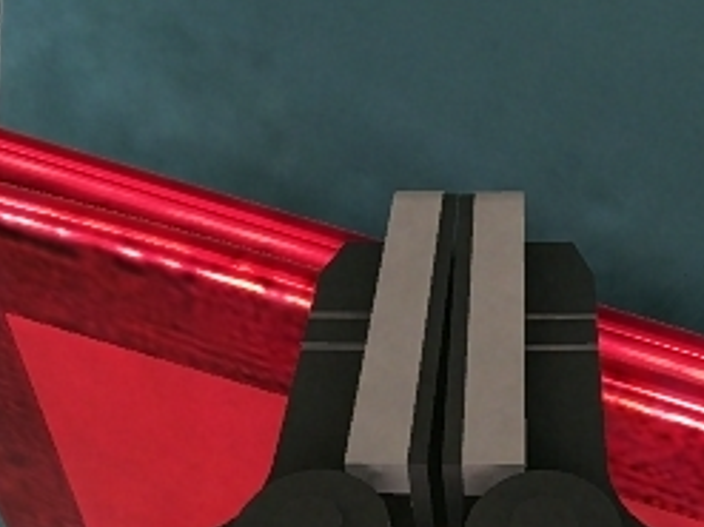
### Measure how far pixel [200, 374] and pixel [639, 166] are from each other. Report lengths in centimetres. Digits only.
8.0

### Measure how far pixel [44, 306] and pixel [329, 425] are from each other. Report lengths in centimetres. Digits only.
7.2

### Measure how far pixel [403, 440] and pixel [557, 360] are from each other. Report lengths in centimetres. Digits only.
1.8

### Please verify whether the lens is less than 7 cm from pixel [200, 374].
no

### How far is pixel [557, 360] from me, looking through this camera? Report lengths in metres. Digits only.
0.101

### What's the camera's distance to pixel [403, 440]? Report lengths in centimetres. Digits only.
9.2

